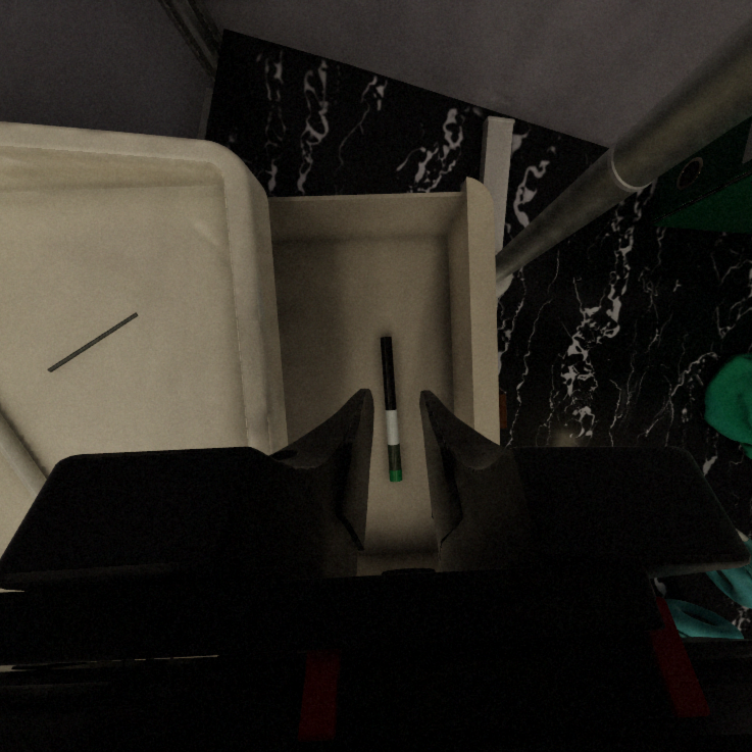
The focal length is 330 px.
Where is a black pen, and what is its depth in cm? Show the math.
Pixel: (394, 438)
Opposite edges: (384, 336), (396, 481)
Span in pixels = √((396 − 384)² + (481 − 336)²) = 145 px
Actual span ≈ 11.3 cm
Depth = focal length × actual span / span in pixels = 330 × 11.3 / 145 = 25.7 cm
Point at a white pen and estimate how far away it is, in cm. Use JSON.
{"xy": [26, 474], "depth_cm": 17.7}
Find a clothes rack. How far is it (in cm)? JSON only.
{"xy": [729, 84], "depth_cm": 10.4}
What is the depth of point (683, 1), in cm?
25.6
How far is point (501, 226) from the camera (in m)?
0.390
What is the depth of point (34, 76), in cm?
24.0
